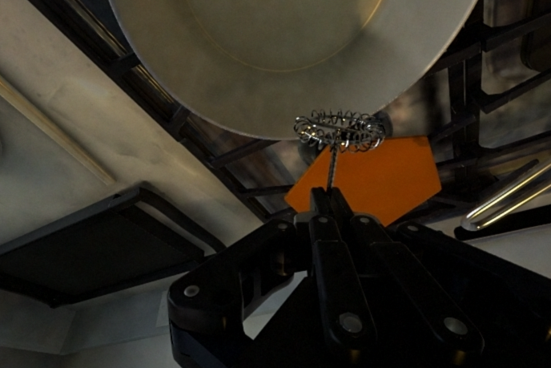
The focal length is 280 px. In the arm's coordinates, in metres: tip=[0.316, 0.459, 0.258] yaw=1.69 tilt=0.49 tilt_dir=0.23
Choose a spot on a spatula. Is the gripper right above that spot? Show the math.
Spatula: pixel (26, 107)
Spot straight below the gripper: (291, 58)
Gap right in the image ≈ -0.279 m
Gap up in the image ≈ -0.028 m
Image right, in the arm's axes = (cos(yaw), sin(yaw)) = (cos(1.69), sin(1.69)) = (-0.119, 0.993)
Image up, in the arm's axes = (-sin(yaw), cos(yaw)) = (-0.993, -0.119)
Move = gap right × image right + gap up × image up = -0.279 × (-0.119, 0.993) + (-0.028) × (-0.993, -0.119) = (0.061, -0.274) m
New position = tip + move = (0.316, 0.459) + (0.061, -0.274) = (0.377, 0.185) m
Distance to move = √(0.061² + (-0.274)²) = 0.281 m
Lined up (within 0.02 m)? 0.281 ≥ 0.02, so no
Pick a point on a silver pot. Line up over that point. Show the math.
Silver pot: pixel (507, 208)
Spot straight below the gripper: (291, 58)
Gap right in the image ≈ 0.131 m
Gap up in the image ≈ -0.021 m
Image right, in the arm's axes = (cos(yaw), sin(yaw)) = (cos(1.69), sin(1.69)) = (-0.119, 0.993)
Image up, in the arm's axes = (-sin(yaw), cos(yaw)) = (-0.993, -0.119)
Move = gap right × image right + gap up × image up = 0.131 × (-0.119, 0.993) + (-0.021) × (-0.993, -0.119) = (0.005, 0.133) m
New position = tip + move = (0.316, 0.459) + (0.005, 0.133) = (0.321, 0.592) m
Distance to move = √(0.005² + 0.133²) = 0.133 m
Lined up already (within 0.02 m)? 0.133 ≥ 0.02, so no
